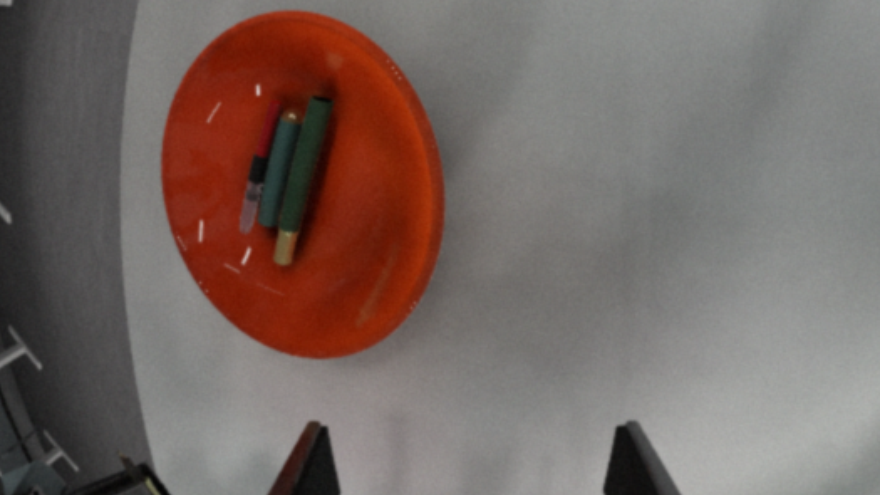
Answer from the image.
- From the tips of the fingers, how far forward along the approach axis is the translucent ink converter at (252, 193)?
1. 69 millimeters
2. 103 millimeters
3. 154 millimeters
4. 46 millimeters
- 2.
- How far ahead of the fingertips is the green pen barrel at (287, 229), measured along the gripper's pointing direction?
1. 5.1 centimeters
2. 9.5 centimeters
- 2.
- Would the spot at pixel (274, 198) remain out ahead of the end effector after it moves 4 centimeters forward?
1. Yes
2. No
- 1.
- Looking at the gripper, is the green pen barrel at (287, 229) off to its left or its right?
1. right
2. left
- 2.
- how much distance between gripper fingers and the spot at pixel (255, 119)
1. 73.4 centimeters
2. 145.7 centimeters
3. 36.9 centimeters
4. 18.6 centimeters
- 4.
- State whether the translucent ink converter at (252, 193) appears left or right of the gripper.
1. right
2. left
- 2.
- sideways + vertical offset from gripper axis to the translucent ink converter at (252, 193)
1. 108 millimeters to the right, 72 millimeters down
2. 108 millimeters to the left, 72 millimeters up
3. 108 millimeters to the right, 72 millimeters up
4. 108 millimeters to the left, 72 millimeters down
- 2.
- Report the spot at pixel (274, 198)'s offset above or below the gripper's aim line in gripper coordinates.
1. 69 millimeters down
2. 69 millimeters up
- 2.
